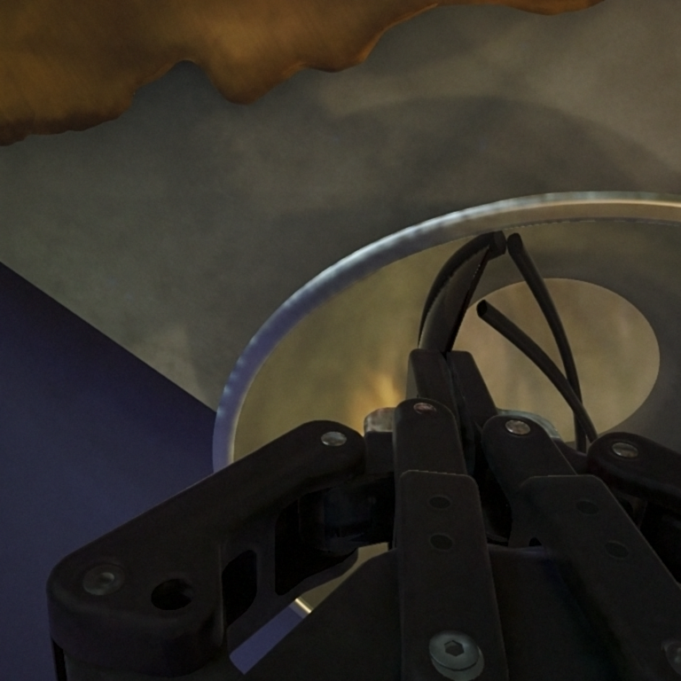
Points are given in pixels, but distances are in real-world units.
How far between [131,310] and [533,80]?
0.169 m

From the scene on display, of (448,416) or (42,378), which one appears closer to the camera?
(448,416)

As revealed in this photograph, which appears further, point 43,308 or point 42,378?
point 43,308

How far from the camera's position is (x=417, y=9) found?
14.2cm

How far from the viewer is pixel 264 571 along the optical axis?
10.9cm

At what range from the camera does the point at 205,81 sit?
21.0 centimetres

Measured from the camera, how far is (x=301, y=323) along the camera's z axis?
0.597ft

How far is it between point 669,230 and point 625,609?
0.138 meters

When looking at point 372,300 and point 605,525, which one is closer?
point 605,525

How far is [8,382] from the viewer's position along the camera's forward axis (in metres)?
0.265

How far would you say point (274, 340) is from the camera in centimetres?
16.4

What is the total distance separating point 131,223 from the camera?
245 millimetres

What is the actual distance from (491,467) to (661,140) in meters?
0.125

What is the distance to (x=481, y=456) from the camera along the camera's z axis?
0.128 meters

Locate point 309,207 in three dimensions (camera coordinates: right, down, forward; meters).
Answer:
(-0.011, -0.045, 0.228)

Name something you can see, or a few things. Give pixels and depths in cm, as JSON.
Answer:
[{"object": "dark sunglasses", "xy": [456, 275], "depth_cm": 17.4}]

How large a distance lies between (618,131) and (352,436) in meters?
0.131

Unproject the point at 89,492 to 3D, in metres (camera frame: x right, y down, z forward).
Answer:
(-0.095, 0.058, 0.257)
